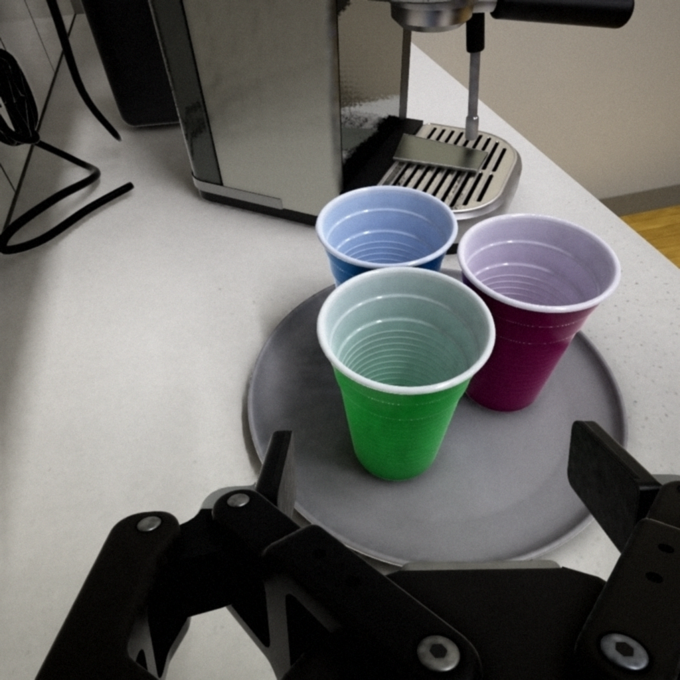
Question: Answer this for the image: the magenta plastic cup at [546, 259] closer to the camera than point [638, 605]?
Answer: No.

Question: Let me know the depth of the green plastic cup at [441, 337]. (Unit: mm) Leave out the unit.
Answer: 307

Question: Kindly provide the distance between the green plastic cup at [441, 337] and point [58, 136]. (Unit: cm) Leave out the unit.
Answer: 66.9

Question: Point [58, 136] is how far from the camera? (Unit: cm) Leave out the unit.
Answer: 71.2

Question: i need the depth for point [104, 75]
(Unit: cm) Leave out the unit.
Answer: 86.9

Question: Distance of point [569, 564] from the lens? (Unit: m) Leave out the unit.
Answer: 0.296

